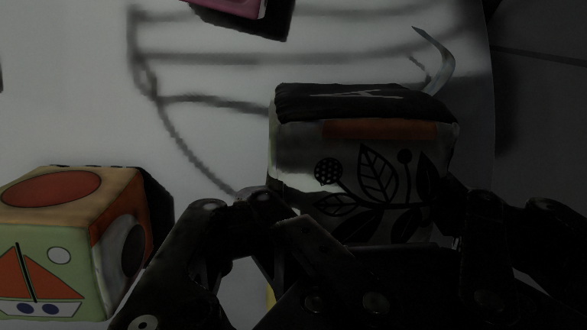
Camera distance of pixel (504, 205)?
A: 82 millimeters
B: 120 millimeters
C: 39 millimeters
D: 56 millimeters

B

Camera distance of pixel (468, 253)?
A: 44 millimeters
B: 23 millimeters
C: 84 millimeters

C

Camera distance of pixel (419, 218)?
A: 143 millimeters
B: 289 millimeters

A

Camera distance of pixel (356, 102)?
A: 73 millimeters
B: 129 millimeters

B

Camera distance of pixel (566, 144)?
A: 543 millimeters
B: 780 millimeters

A

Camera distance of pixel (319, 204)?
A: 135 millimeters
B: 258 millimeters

A

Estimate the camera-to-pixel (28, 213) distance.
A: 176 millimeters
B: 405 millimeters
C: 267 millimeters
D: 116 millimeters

A

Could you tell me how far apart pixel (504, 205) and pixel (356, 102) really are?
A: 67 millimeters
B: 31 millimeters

A

